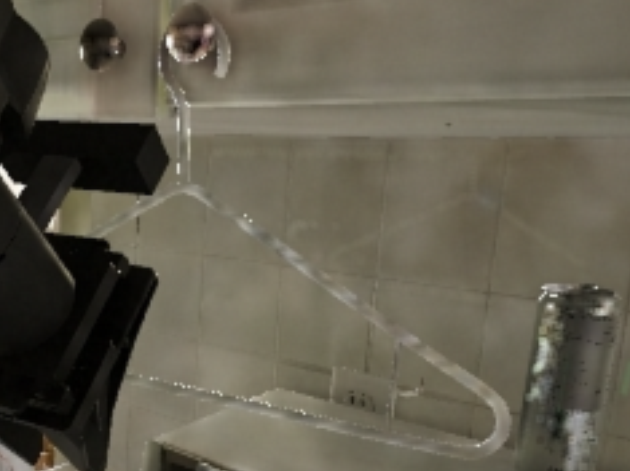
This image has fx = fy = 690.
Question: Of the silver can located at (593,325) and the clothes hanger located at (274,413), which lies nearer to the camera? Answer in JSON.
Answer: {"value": "clothes hanger"}

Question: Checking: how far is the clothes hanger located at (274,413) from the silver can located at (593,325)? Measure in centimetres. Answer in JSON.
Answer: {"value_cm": 25.7}

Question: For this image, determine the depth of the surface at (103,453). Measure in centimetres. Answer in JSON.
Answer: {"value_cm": 35.8}

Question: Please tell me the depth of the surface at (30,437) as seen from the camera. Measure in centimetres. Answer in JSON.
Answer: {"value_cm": 36.6}

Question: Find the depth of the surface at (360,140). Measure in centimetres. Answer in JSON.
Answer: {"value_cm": 75.4}

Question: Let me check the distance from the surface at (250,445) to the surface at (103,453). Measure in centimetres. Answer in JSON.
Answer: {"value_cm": 24.5}

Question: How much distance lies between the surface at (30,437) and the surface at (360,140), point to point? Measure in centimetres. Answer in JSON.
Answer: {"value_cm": 48.5}

